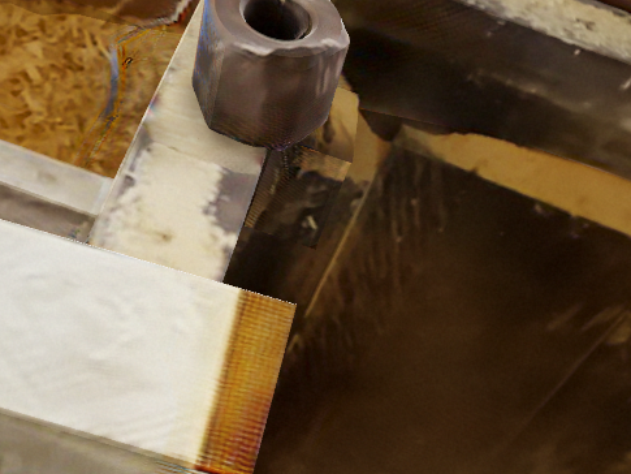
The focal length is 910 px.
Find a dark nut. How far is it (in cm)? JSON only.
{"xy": [262, 74], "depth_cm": 26.7}
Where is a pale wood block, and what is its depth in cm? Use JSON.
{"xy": [4, 348], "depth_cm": 18.4}
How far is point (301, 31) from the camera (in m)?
0.288
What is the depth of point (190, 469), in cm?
17.7
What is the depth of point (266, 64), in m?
0.264
